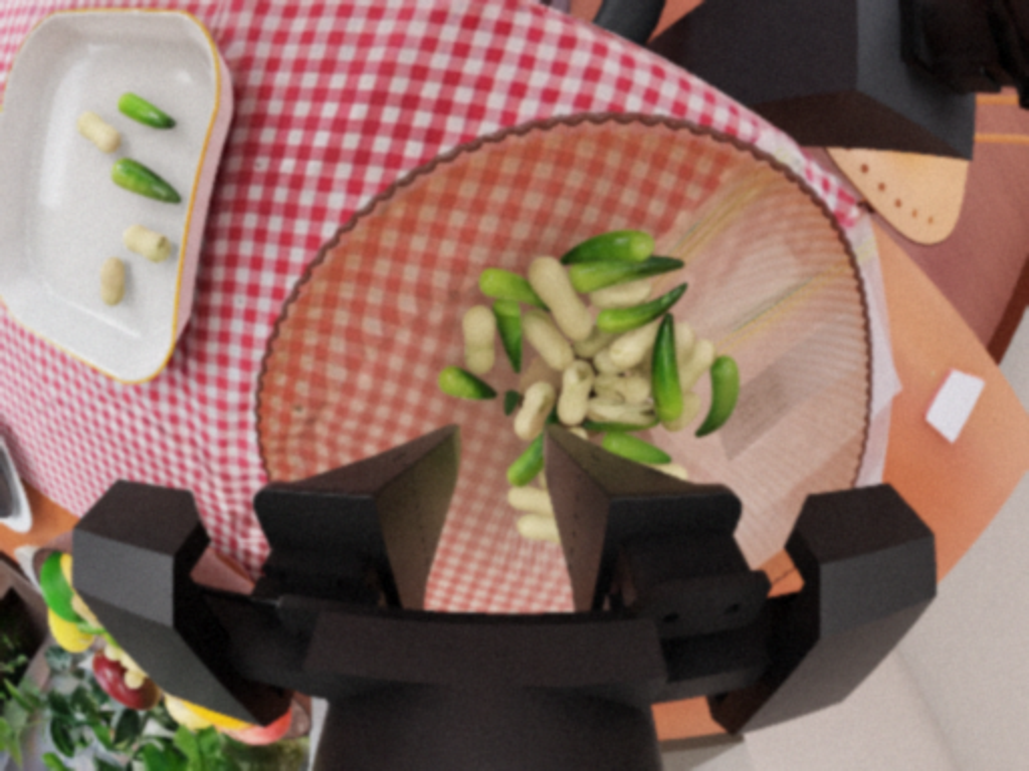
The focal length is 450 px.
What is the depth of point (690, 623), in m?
0.068
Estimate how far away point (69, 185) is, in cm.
16.2
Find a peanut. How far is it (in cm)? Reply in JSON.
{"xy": [475, 358], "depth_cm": 21.0}
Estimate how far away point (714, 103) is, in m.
0.178
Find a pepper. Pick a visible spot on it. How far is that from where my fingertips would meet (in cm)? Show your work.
Where the fingertips would meet: at (502, 433), depth ~ 15.4 cm
Pepper: at (670, 402), depth ~ 21.0 cm
Forward = object depth - fingertip depth = 21.0 - 15.4 = 5.6 cm
Right of the fingertips ~ 8.0 cm
Down from the fingertips ~ -0.8 cm
Distance = sqrt(forward**2 + right**2 + down**2) = sqrt(5.6**2 + 8.0**2 + (-0.8)**2) = 9.8 cm
